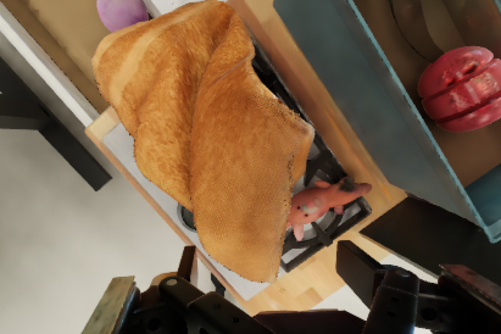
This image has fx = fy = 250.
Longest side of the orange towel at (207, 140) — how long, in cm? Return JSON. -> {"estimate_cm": 20.6}
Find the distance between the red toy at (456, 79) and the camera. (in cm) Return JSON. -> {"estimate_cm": 16.2}
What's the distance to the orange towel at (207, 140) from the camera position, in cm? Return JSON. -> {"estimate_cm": 17.2}
